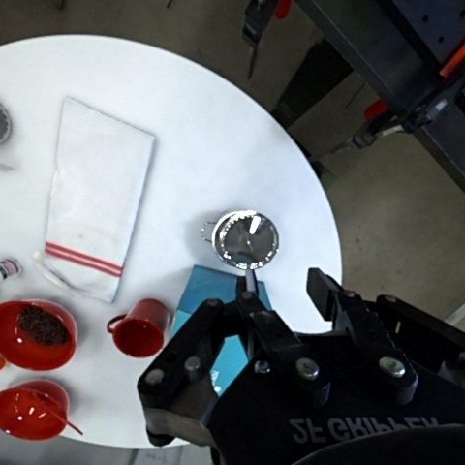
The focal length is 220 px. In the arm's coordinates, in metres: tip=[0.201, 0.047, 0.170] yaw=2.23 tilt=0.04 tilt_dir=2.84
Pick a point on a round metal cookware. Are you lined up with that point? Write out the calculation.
Round metal cookware: pixel (247, 230)
Spot straight below the gripper: (250, 227)
Gap right in the image ≈ -0.004 m
Gap up in the image ≈ -0.004 m
Image right, in the arm's axes = (cos(yaw), sin(yaw)) = (cos(2.23), sin(2.23)) = (-0.612, 0.790)
Image up, in the arm's axes = (-sin(yaw), cos(yaw)) = (-0.790, -0.612)
Move = gap right × image right + gap up × image up = -0.004 × (-0.612, 0.790) + (-0.004) × (-0.790, -0.612) = (0.006, -0.001) m
New position = tip + move = (0.201, 0.047) + (0.006, -0.001) = (0.207, 0.046) m
Distance to move = √(0.006² + (-0.001)²) = 0.006 m
Lined up (within 0.02 m)? 0.006 < 0.02, so yes
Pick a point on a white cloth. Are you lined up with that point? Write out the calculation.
White cloth: pixel (118, 155)
Spot straight below the gripper: (250, 227)
Gap right in the image ≈ -0.214 m
Gap up in the image ≈ 0.114 m
Image right, in the arm's axes = (cos(yaw), sin(yaw)) = (cos(2.23), sin(2.23)) = (-0.612, 0.790)
Image up, in the arm's axes = (-sin(yaw), cos(yaw)) = (-0.790, -0.612)
Move = gap right × image right + gap up × image up = -0.214 × (-0.612, 0.790) + 0.114 × (-0.790, -0.612) = (0.041, -0.239) m
New position = tip + move = (0.201, 0.047) + (0.041, -0.239) = (0.242, -0.192) m
Distance to move = √(0.041² + (-0.239)²) = 0.242 m
Lined up (within 0.02 m)? 0.242 ≥ 0.02, so no
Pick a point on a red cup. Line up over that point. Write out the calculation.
Red cup: pixel (128, 338)
Spot straight below the gripper: (250, 227)
Gap right in the image ≈ -0.239 m
Gap up in the image ≈ -0.218 m
Image right, in the arm's axes = (cos(yaw), sin(yaw)) = (cos(2.23), sin(2.23)) = (-0.612, 0.790)
Image up, in the arm's axes = (-sin(yaw), cos(yaw)) = (-0.790, -0.612)
Move = gap right × image right + gap up × image up = -0.239 × (-0.612, 0.790) + (-0.218) × (-0.790, -0.612) = (0.318, -0.055) m
New position = tip + move = (0.201, 0.047) + (0.318, -0.055) = (0.519, -0.008) m
Distance to move = √(0.318² + (-0.055)²) = 0.323 m
Lined up before moving (within 0.02 m)? 0.323 ≥ 0.02, so no
